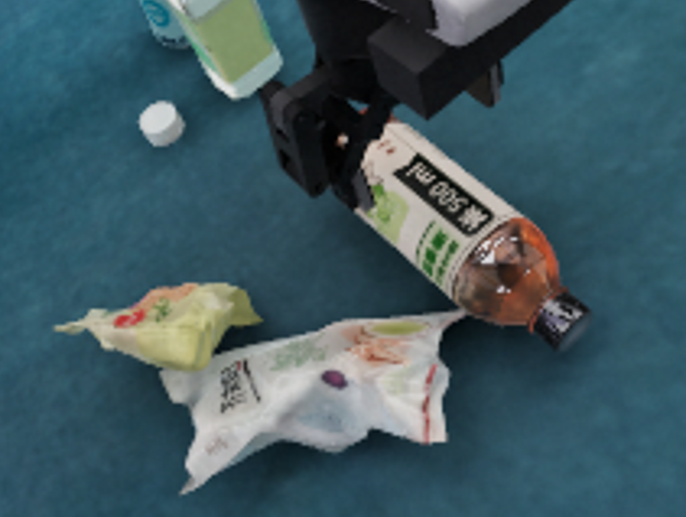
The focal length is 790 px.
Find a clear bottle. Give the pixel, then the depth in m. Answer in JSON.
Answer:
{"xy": [232, 30], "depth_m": 0.575}

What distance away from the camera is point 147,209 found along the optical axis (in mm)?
606

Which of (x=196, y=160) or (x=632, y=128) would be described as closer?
(x=632, y=128)

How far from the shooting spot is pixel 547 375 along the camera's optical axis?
0.485 meters

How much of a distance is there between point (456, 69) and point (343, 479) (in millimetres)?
293

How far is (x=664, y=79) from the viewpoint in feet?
1.828

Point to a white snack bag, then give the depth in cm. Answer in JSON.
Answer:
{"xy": [258, 401], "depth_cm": 45.7}

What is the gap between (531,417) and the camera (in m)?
0.477

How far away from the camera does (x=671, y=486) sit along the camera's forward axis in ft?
1.467

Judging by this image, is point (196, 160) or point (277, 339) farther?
point (196, 160)

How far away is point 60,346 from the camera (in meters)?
0.567

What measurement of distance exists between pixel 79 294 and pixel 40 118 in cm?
19.3

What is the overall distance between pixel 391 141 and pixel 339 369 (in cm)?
14.8

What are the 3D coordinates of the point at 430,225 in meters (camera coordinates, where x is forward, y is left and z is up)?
(0.475, -0.051, 0.021)

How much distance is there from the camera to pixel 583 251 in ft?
1.686

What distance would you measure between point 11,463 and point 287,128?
335 millimetres

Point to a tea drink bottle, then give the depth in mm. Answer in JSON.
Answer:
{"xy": [469, 265], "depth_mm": 460}

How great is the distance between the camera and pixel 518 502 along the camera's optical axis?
0.459 m

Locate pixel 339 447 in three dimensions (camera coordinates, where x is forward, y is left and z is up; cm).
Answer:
(47.7, 0.3, -10.5)

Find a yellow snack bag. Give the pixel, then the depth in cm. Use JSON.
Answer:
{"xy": [141, 330], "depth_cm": 46.2}

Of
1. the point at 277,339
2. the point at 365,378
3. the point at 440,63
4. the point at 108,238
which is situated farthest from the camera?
the point at 108,238
